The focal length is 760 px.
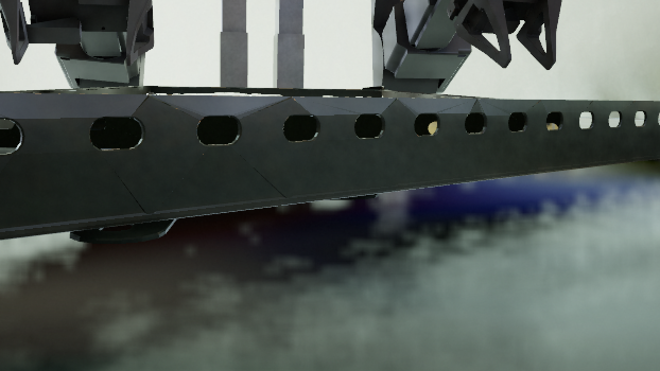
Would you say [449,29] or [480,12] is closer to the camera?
[480,12]

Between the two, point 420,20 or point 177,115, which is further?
point 420,20

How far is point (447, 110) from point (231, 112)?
8.0 centimetres

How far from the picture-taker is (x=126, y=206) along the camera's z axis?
152 mm

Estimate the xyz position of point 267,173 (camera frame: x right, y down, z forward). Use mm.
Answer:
(-14, -3, 177)

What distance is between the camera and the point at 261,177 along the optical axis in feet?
0.578

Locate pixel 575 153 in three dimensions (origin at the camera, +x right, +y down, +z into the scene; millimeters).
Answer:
(92, -12, 285)

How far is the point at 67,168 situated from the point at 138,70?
98.6 cm

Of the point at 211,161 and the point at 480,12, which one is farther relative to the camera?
the point at 480,12

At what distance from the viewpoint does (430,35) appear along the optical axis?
3.214 feet

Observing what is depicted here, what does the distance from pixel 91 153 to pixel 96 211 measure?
0.037 ft

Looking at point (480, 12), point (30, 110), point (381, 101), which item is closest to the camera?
point (30, 110)

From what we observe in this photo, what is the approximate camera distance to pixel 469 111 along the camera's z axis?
9.17 inches

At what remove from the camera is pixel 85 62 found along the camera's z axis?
1020mm

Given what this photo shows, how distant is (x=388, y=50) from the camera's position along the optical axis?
1061 mm

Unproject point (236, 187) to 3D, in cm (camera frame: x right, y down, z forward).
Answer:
(-2.1, 0.0, 17.1)

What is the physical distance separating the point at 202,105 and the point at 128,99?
1.8 cm

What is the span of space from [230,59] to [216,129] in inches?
36.90

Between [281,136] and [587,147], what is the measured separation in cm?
15.7

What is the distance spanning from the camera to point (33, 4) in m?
0.776

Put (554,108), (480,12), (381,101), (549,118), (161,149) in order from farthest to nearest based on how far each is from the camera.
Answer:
(480,12), (549,118), (554,108), (381,101), (161,149)

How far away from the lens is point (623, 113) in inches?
12.23

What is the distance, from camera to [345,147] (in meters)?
0.195
